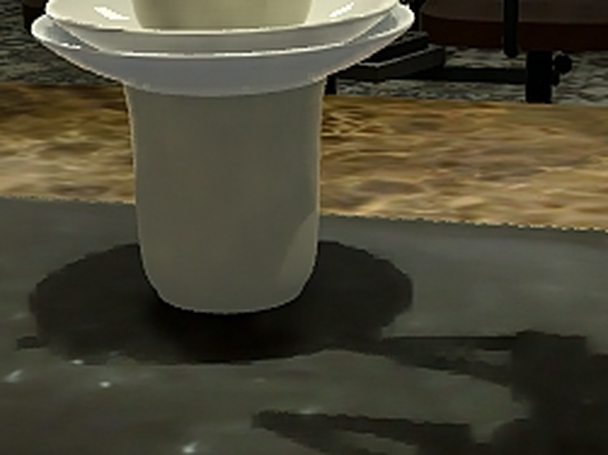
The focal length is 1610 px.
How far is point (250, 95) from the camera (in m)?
0.64
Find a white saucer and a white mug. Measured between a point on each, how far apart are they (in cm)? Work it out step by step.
White saucer: at (267, 76), depth ~ 61.9 cm
White mug: at (211, 189), depth ~ 66.0 cm
Difference in the image plane ~ 4.7 cm
Depth difference = 66.0 - 61.9 = 4.1 cm
Distance = sqrt(difference in the image plane**2 + depth difference**2) = sqrt(4.7**2 + 4.1**2) = 6.2 cm
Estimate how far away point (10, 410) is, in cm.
59.7
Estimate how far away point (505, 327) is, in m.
0.66
